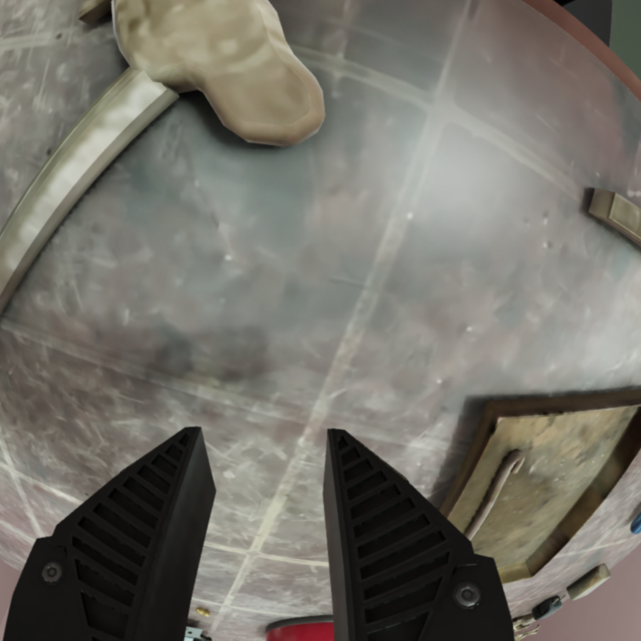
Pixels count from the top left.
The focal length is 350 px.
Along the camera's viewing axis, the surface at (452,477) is 0.19 m out.
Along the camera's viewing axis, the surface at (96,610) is 0.04 m out.
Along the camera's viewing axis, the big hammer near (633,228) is 0.11 m out.
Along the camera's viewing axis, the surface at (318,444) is 0.18 m out.
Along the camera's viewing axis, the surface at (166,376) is 0.15 m out.
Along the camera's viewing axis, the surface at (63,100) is 0.10 m out.
